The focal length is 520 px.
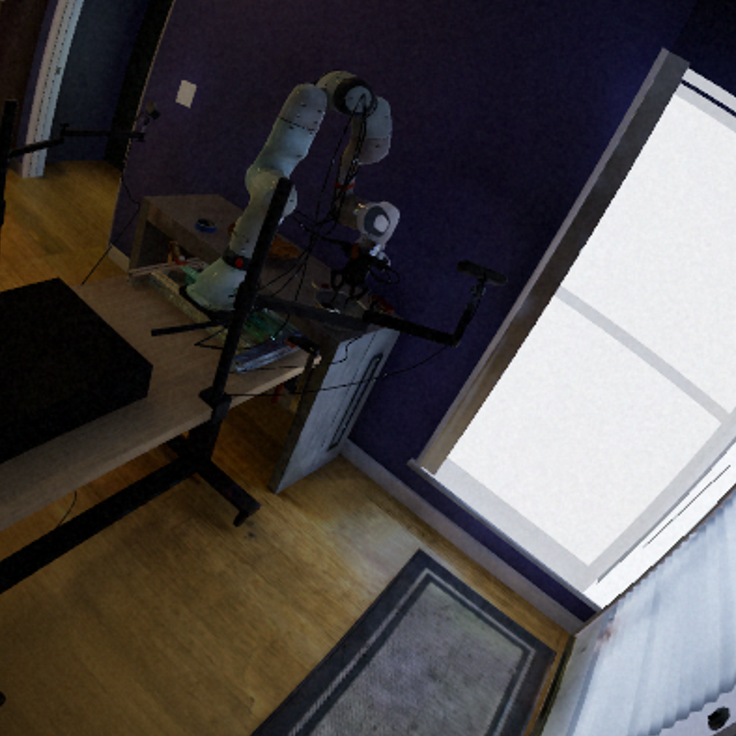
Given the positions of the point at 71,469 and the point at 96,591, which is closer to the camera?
the point at 71,469

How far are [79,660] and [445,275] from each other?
1.807 metres

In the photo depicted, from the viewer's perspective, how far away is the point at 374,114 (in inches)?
50.37

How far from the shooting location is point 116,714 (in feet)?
3.626

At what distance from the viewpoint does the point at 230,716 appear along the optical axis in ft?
4.087

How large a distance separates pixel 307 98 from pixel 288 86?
1.082 metres

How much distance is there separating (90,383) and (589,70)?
1732mm

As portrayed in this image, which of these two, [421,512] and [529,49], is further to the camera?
[421,512]

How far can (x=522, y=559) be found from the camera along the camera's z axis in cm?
207.9

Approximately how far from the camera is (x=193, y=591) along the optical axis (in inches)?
61.04

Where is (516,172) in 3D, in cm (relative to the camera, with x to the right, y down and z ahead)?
(51.4, -69.2, 170.8)

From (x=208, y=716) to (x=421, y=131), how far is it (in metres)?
2.095

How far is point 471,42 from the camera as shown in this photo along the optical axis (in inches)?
64.69

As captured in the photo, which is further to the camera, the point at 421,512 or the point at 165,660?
the point at 421,512

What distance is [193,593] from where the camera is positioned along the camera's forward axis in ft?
5.067

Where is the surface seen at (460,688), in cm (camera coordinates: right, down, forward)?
(33.1, 113.6, 160.2)

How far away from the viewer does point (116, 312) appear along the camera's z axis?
1.297 meters

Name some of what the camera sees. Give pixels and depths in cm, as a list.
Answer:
- door mat (441, 649): 172.4 cm
